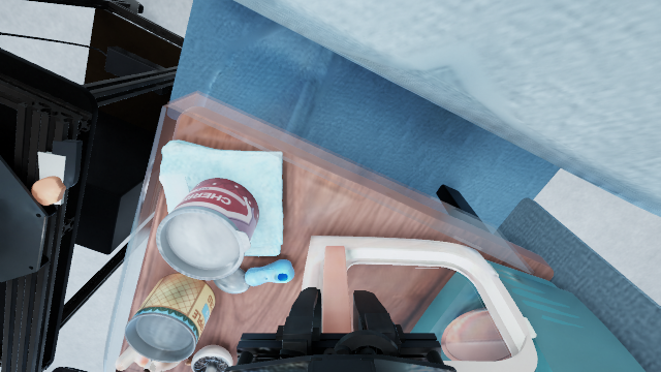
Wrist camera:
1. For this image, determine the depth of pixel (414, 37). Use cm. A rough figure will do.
17 centimetres
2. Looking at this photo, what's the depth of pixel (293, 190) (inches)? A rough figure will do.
11 inches
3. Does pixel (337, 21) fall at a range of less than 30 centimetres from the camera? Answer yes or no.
Yes
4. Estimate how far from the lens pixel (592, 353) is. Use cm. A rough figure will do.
22 centimetres
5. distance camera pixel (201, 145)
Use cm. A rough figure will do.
27 centimetres
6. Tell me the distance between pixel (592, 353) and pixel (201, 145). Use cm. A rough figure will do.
34 centimetres
